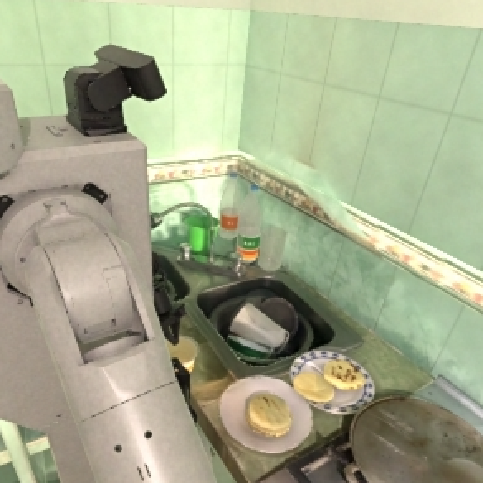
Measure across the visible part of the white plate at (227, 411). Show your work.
Real size ≈ 21.9 cm
Edge pixels: (223, 393), (307, 435)
Size in the image = √((307 − 223)² + (435 − 393)²) = 94 px
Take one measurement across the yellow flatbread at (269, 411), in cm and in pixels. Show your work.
Real size ≈ 9.8 cm
Edge pixels: (248, 411), (290, 411)
Size in the image = 290 − 248 = 42 px
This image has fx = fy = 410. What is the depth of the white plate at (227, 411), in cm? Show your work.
Depth = focal length × real size ÷ size in the image = 410 × 21.9 ÷ 94 = 95.5 cm
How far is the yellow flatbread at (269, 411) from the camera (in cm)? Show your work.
Depth = focal length × real size ÷ size in the image = 410 × 9.8 ÷ 42 = 95.7 cm
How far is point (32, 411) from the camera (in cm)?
68.8
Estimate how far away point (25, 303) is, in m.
0.581
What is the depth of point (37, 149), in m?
0.497
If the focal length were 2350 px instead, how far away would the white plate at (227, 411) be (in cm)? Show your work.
Depth = focal length × real size ÷ size in the image = 2350 × 21.9 ÷ 94 = 547.5 cm
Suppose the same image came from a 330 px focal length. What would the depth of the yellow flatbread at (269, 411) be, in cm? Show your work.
Depth = focal length × real size ÷ size in the image = 330 × 9.8 ÷ 42 = 77.0 cm
